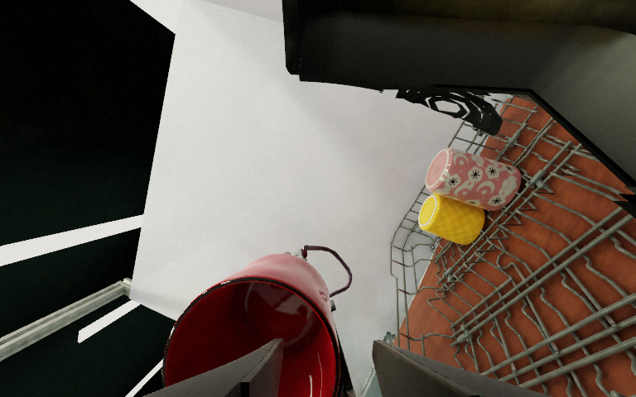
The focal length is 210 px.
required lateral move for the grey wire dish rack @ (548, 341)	Right
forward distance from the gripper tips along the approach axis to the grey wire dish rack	0.084 m
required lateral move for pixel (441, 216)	Right
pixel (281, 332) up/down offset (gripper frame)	0.053 m down
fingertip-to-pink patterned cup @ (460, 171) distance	0.351 m
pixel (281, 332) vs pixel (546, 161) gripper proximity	Pixel (281, 332)
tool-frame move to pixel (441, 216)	0.228 m right; 0.031 m down; 0.288 m forward
